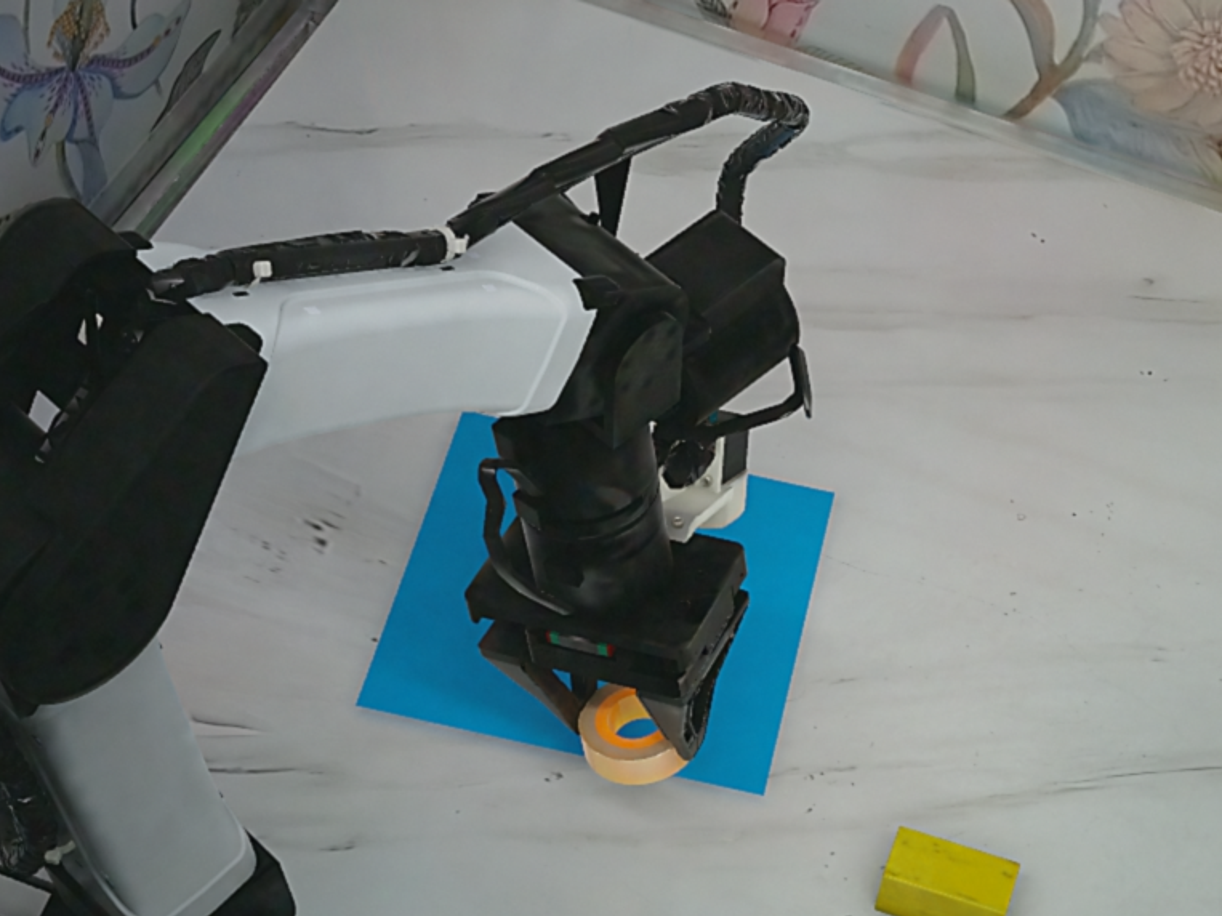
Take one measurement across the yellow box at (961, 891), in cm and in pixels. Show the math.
Physical size ~ 5.8 cm
Opposite edges: (886, 867), (1008, 906)
Apparent size = sqrt((1008 - 886)**2 + (906 - 867)**2) = 128 px
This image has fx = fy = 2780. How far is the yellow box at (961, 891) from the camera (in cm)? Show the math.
Distance = focal length * physical size / apparent size = 2780 * 5.8 / 128 = 126.0 cm
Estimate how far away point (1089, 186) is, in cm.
160.7
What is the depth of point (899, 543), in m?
1.411
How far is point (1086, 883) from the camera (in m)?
1.291
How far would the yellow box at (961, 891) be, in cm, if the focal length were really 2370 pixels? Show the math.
Distance = focal length * physical size / apparent size = 2370 * 5.8 / 128 = 107.4 cm
